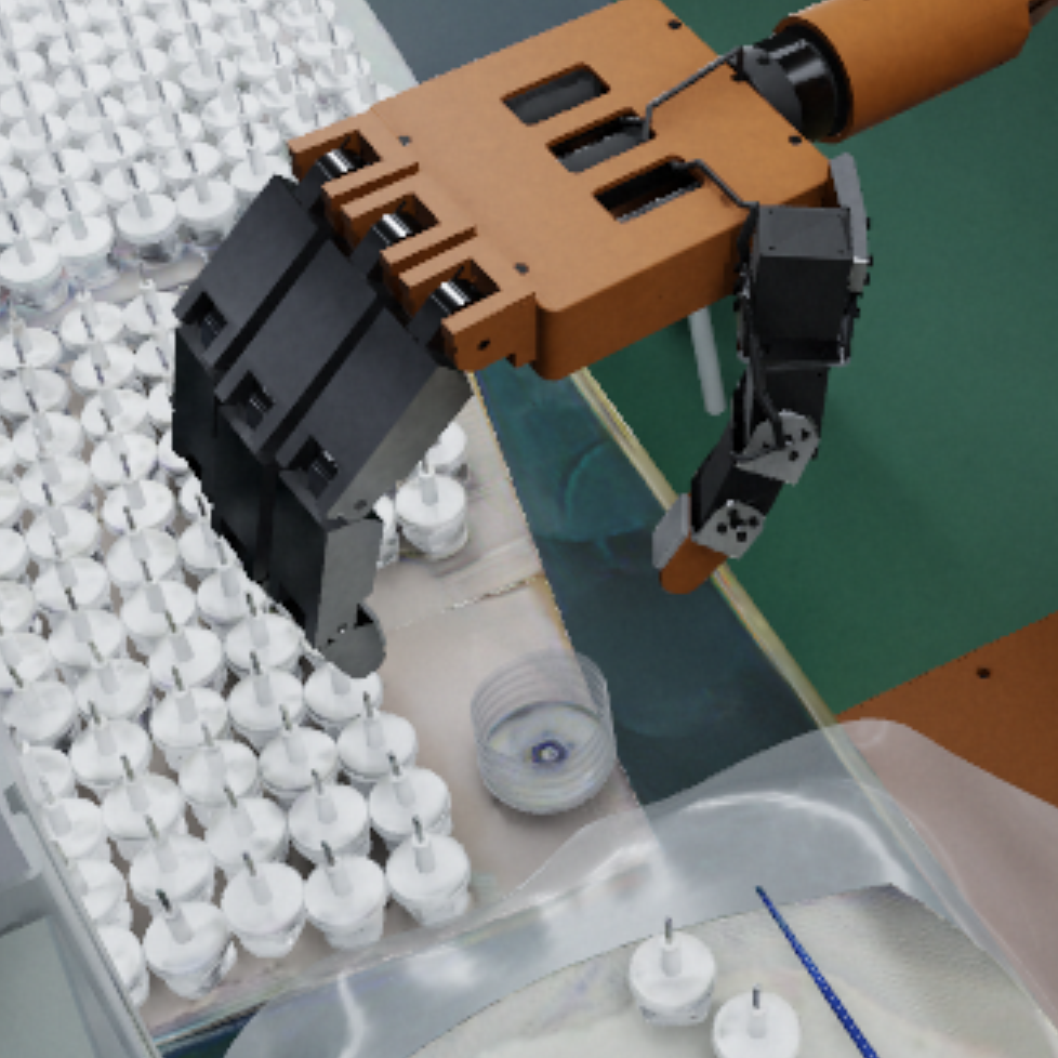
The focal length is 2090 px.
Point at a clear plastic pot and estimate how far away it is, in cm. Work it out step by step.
Position in the image: (527, 715)
Edges: (530, 652), (556, 811)
Size in the image = sqrt((556 - 530)**2 + (811 - 652)**2) = 161 px
Real size ~ 7.3 cm
Distance = focal length * real size / size in the image = 2090 * 7.3 / 161 = 94.8 cm
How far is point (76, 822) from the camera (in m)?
0.918
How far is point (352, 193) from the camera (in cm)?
69.9
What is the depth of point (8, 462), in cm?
106.9
